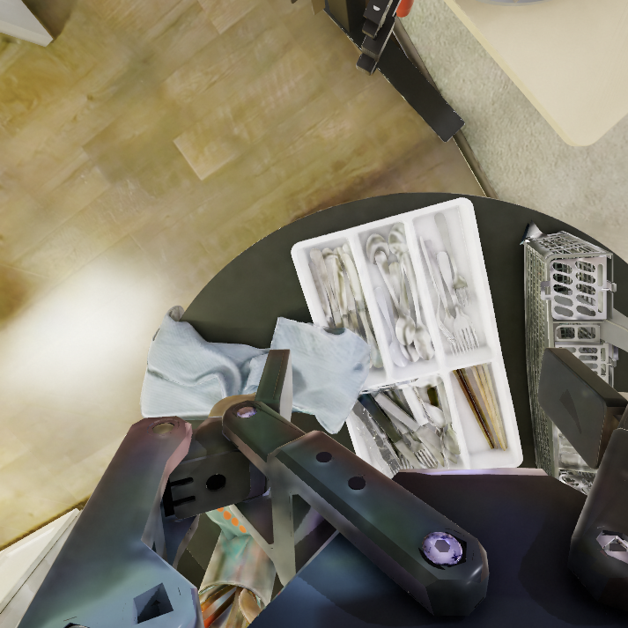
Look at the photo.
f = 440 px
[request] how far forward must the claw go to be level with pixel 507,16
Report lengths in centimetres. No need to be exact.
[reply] About 32 cm.
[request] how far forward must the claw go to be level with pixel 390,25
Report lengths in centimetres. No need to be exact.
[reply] About 37 cm.
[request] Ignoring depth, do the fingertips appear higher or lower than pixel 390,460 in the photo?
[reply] Higher.
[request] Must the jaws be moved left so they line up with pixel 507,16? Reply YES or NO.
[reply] NO
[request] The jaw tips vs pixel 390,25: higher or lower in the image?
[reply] Lower.
